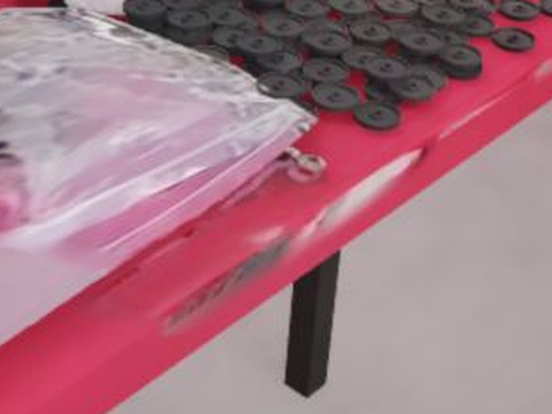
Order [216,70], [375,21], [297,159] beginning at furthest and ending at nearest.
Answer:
[375,21] > [216,70] > [297,159]

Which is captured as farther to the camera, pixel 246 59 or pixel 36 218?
pixel 246 59

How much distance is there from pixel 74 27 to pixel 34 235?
26.1 cm

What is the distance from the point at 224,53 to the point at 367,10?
138 millimetres

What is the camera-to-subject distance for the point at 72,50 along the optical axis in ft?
3.22

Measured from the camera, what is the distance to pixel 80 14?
40.62 inches

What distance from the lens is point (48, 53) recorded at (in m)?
0.97

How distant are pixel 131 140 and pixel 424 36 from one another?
0.890 ft

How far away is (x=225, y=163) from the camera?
877 mm

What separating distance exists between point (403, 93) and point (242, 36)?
0.440 ft

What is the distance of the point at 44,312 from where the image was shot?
750 mm

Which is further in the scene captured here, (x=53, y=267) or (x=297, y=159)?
(x=297, y=159)

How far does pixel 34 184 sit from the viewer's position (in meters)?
0.84

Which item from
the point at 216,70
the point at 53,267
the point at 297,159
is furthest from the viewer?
the point at 216,70

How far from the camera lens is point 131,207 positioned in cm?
83.0

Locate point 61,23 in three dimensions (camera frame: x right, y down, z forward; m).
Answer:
(-0.164, -0.140, 1.015)

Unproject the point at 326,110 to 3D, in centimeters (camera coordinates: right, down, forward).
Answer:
(3.6, -6.9, 95.5)

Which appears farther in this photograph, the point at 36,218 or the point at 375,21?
the point at 375,21

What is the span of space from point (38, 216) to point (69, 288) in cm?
6.8

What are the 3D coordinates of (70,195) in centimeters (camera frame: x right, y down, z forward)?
(-12.8, -0.7, 83.4)

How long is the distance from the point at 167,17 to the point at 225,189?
0.755ft

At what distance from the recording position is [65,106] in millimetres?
913

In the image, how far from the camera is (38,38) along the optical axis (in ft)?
3.25
